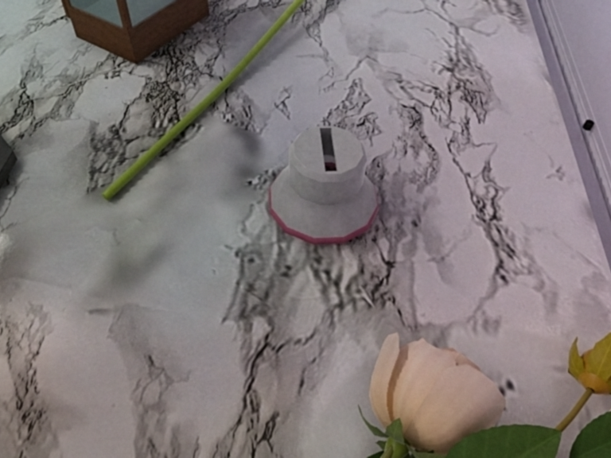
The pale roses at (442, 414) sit 205 millimetres from the camera.
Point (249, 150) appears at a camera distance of 367 millimetres.
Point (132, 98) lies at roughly 395 millimetres from the camera.
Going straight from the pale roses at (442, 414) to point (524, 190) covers 202 millimetres.
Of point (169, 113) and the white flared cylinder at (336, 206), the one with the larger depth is point (169, 113).
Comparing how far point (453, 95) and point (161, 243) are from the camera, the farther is point (453, 95).
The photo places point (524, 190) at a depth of 355 millimetres.
